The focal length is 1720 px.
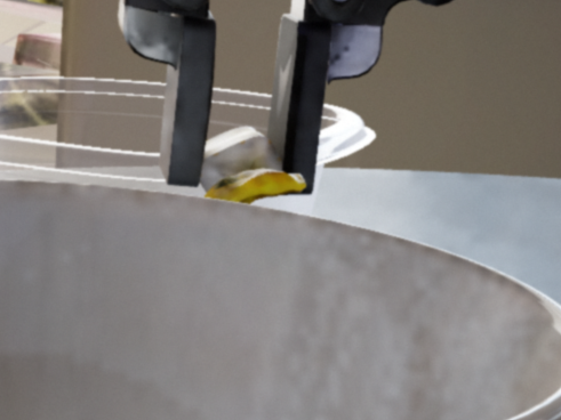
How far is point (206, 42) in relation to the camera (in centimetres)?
35.8

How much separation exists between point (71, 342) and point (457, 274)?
0.077 m

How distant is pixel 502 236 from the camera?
0.722 m

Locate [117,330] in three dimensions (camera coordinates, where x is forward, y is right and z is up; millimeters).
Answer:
(326, -31, -23)

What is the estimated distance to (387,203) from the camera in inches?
30.44

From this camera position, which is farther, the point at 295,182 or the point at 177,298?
the point at 295,182

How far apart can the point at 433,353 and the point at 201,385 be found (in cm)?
5.0

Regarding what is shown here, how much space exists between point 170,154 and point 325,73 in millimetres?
37

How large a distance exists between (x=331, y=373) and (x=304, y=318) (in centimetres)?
1.2

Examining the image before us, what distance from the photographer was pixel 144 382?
324 mm

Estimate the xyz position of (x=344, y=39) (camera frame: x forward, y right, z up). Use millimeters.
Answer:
(366, 14, 36)

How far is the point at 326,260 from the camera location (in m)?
0.316

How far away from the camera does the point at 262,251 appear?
1.056 ft

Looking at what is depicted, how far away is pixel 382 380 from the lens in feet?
0.993

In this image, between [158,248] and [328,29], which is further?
[328,29]

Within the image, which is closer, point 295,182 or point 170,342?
point 170,342

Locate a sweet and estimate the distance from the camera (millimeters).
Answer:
(230,155), 365 millimeters

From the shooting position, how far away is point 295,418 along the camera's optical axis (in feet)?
1.027
